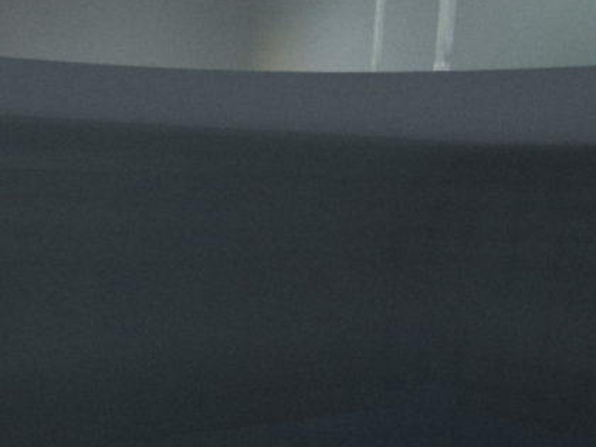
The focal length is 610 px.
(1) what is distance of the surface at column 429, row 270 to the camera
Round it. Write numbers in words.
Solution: six centimetres
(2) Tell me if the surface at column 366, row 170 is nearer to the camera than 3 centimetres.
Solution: no
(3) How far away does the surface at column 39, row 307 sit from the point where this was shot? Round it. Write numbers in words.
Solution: four centimetres
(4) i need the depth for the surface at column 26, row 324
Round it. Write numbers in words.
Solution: four centimetres
